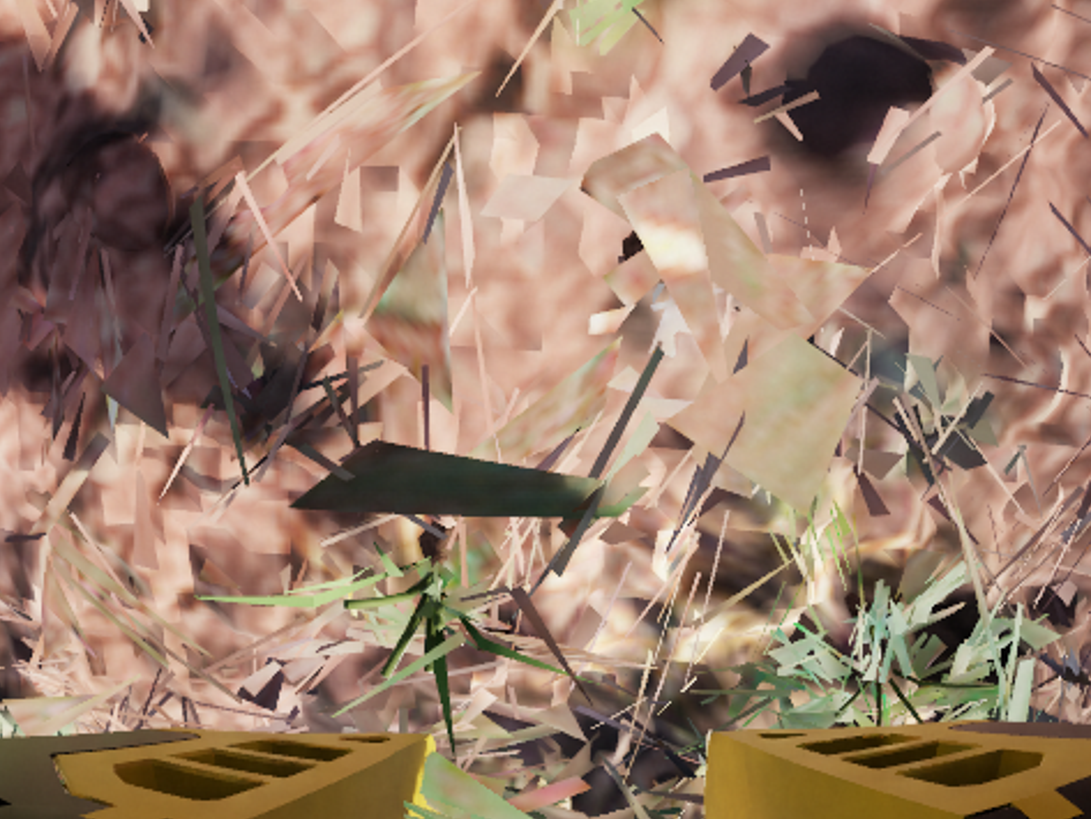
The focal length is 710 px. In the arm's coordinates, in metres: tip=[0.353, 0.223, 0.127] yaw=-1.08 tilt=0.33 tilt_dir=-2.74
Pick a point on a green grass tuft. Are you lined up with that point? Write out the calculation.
Green grass tuft: at (441, 610)
Going straight down, the gripper lands at: (574, 650)
Gap right in the image ~ -0.021 m
Gap up in the image ~ 0.011 m
Image right, in the arm's axes = (cos(yaw), sin(yaw)) = (cos(-1.08), sin(-1.08)) = (0.471, -0.882)
Image up, in the arm's axes = (-sin(yaw), cos(yaw)) = (0.882, 0.471)
Move = gap right * image right + gap up * image up = -0.021 * (0.471, -0.882) + 0.011 * (0.882, 0.471) = (0.000, 0.024) m
New position = tip + move = (0.353, 0.223) + (0.000, 0.024) = (0.353, 0.247) m
Distance to move = sqrt(0.000**2 + 0.024**2) = 0.024 m
Lined up (within 0.02 m)? 0.024 >= 0.02, so no
